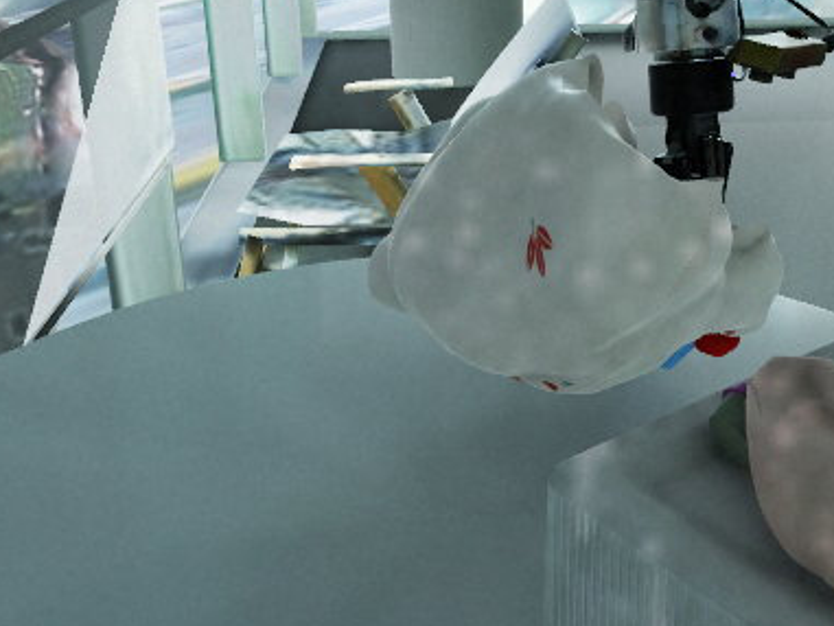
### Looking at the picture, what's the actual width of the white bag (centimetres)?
25.5

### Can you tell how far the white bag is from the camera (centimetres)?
71.3

